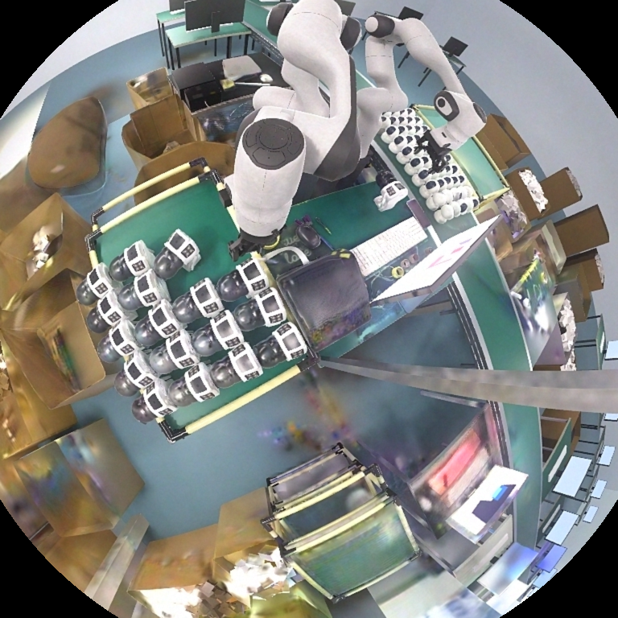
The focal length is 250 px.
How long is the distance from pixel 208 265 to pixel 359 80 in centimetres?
167.4

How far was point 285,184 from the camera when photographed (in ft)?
0.86

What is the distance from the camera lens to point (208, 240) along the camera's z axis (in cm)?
81.3

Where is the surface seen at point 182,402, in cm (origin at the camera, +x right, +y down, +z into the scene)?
(-34.9, 25.8, 59.5)

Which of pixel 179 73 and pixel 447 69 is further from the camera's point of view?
pixel 179 73

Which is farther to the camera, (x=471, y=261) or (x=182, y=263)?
(x=471, y=261)

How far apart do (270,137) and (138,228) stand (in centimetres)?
80.6

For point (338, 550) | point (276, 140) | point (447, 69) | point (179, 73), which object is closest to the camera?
point (276, 140)

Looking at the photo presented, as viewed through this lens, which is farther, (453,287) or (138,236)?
(453,287)

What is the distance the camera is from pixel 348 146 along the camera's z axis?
292 mm

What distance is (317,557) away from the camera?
29.89 inches

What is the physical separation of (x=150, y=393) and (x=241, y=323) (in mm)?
335

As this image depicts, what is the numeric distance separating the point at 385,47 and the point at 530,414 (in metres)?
2.21

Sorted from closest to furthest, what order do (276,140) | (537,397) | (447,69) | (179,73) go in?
(537,397)
(276,140)
(447,69)
(179,73)

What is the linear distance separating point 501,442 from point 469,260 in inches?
46.01

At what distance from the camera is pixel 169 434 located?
643mm

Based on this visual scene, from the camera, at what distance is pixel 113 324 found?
59.5 centimetres

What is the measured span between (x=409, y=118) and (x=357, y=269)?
3.740 feet

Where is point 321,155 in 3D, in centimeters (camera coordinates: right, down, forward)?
(1.7, -21.2, 30.1)

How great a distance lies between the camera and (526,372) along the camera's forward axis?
0.555 feet

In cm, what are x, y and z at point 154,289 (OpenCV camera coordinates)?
(-43.2, -5.5, 60.9)

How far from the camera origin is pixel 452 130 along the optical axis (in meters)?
0.55

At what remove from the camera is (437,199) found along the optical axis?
3.380 feet
